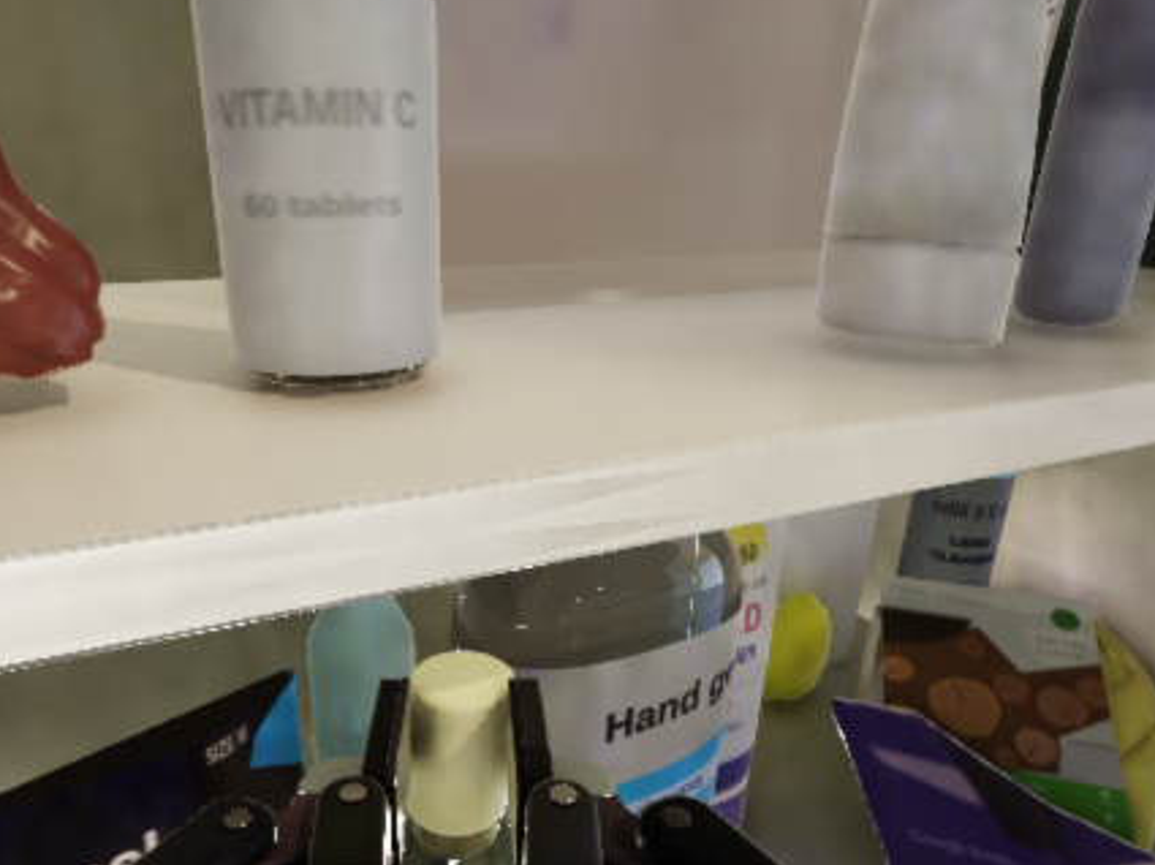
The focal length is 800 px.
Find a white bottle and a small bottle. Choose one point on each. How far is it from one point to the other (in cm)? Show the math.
White bottle: at (974, 36), depth ≈ 16.3 cm
Small bottle: at (322, 99), depth ≈ 13.7 cm
Gap across the image ≈ 13.1 cm
Depth gap = 16.3 - 13.7 = 2.6 cm
Total distance = sqrt(gap across the image^2 + depth gap^2) = sqrt(13.1^2 + 2.6^2) = 13.4 cm
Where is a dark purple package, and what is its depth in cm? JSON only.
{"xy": [947, 852], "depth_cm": 31.8}
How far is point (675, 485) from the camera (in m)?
0.128
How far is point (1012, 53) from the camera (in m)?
0.165
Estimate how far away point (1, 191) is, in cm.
13.5
